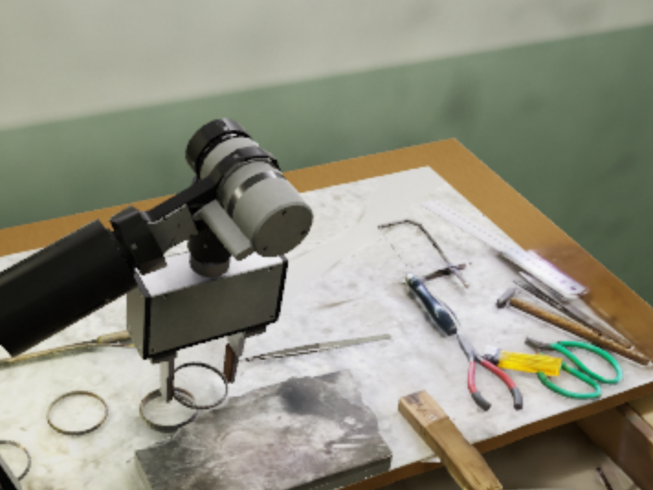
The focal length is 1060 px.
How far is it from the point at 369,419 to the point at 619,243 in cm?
119.8

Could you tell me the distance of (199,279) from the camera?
0.950 meters

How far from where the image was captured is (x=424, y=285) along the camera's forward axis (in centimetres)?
133.8

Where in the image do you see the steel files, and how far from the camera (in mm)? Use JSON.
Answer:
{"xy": [584, 316], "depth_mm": 1326}

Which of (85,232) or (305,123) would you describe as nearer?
(85,232)

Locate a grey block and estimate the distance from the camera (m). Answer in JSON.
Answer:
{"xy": [294, 430], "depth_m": 1.100}

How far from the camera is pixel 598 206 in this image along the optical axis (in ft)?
6.782

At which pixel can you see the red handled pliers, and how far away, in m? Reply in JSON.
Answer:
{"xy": [475, 356], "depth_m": 1.244}

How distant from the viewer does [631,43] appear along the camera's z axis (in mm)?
1857

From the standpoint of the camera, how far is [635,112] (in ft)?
6.447

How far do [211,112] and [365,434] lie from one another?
607 millimetres

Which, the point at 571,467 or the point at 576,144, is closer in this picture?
the point at 571,467

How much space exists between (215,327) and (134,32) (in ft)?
1.824

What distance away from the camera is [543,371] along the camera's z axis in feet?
4.026

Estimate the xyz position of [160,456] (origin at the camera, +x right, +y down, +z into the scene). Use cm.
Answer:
(-16.6, 21.2, 105.6)

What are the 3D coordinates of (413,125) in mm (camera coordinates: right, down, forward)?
(141, -193, 1721)

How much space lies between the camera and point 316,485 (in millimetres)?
1049

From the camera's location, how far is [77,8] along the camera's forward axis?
1344 mm

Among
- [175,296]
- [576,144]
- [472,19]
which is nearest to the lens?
[175,296]

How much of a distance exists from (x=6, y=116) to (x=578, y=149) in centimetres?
104.5
